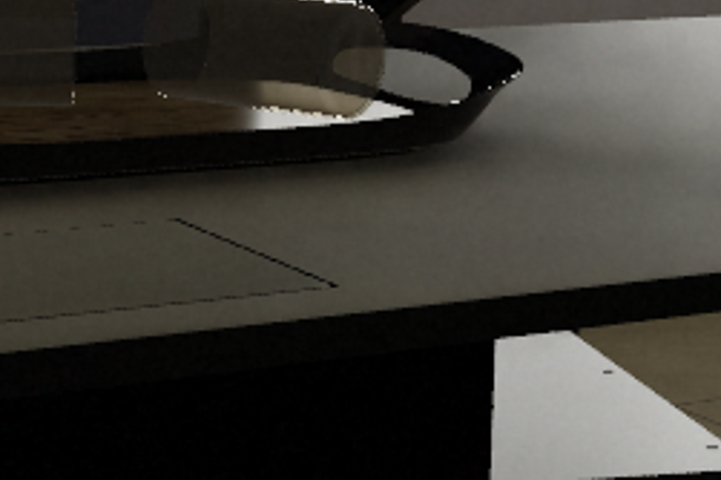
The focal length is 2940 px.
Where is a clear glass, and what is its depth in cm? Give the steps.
Position in the image: (228, 53)
Endpoints: (143, 36), (384, 65)
Apparent size = sqrt((384 - 143)**2 + (65 - 36)**2) = 243 px
Actual size ~ 13.3 cm
Depth = focal length * actual size / apparent size = 2940 * 13.3 / 243 = 160.9 cm
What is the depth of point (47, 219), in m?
1.333
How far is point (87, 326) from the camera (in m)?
1.140
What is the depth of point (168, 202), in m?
1.384
